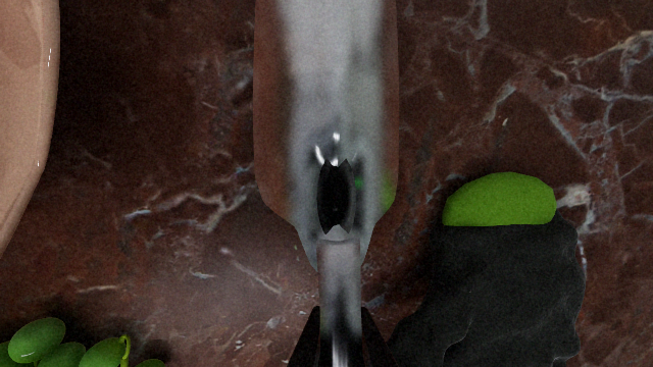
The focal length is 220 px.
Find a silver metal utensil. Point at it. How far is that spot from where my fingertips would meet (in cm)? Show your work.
Where the fingertips would meet: at (339, 316), depth ≈ 8.9 cm
Silver metal utensil: at (298, 124), depth ≈ 6.8 cm
Ahead = object depth - fingertip depth = 6.8 - 8.9 = -2.1 cm
Right of the fingertips ≈ -1.4 cm
Down from the fingertips ≈ -7.3 cm
Straight-line distance = sqrt(ahead^2 + right^2 + down^2) = sqrt((-2.1)^2 + (-1.4)^2 + (-7.3)^2) = 7.7 cm
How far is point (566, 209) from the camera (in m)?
0.163
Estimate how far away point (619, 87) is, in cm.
15.3
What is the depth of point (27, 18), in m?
0.083
